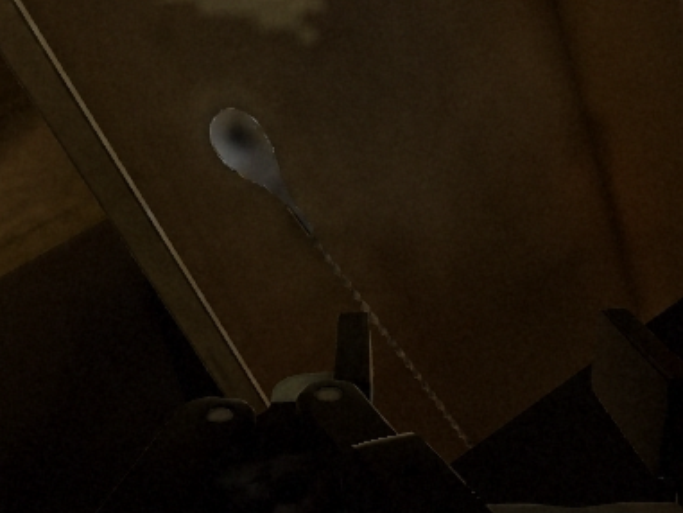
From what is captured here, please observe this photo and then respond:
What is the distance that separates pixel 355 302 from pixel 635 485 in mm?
175

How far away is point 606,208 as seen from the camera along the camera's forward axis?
424mm

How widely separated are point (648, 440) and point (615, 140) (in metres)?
0.29

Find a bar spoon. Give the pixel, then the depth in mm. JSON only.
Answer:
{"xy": [250, 147], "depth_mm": 323}

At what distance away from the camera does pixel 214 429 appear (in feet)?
0.36

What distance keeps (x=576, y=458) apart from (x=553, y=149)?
0.20 meters

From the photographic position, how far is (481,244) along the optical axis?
395 mm

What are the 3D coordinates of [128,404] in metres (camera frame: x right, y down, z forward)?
(-0.132, 0.091, 0.420)

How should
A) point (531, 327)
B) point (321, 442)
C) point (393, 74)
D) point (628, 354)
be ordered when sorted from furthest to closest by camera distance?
1. point (531, 327)
2. point (393, 74)
3. point (628, 354)
4. point (321, 442)

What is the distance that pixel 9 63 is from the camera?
20.3 centimetres

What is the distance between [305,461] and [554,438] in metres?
0.18

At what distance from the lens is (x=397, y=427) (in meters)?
0.41

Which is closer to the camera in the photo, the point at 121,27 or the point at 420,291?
the point at 121,27

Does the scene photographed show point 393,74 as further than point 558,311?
No

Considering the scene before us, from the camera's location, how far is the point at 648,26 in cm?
31.7

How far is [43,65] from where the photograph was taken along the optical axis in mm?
206

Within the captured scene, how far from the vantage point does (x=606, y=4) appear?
33.3 centimetres

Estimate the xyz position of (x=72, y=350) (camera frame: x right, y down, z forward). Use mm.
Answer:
(-206, 72, 521)
